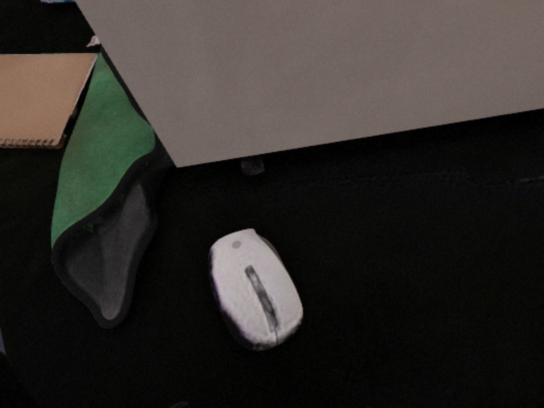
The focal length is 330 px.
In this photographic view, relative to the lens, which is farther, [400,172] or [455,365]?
[400,172]

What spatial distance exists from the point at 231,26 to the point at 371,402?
26.5cm

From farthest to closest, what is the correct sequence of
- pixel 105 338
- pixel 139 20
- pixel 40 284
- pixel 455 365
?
pixel 40 284 → pixel 105 338 → pixel 455 365 → pixel 139 20

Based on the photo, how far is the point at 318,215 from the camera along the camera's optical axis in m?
0.305

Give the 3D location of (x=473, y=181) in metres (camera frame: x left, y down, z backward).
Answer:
(-0.184, -0.021, -0.311)

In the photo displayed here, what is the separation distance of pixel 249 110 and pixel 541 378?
0.281m

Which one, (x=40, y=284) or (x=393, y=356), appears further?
(x=40, y=284)

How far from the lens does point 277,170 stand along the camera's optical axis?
0.330 meters

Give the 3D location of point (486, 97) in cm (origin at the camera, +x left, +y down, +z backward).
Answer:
(-17.0, -8.5, -27.0)

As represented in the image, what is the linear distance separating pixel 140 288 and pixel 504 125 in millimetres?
380

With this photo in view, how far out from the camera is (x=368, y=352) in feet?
0.833

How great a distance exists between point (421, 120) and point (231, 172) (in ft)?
0.585

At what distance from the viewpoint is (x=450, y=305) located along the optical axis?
10.43 inches

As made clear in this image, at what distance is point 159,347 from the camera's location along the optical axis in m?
0.264

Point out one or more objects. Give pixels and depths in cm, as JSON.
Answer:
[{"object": "spiral notebook", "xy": [47, 107], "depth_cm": 38.0}, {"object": "white computer mouse", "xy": [246, 255], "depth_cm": 25.5}]

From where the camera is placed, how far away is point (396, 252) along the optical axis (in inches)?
11.26

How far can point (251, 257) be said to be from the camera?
0.254 metres

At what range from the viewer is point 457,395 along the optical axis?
0.239 m
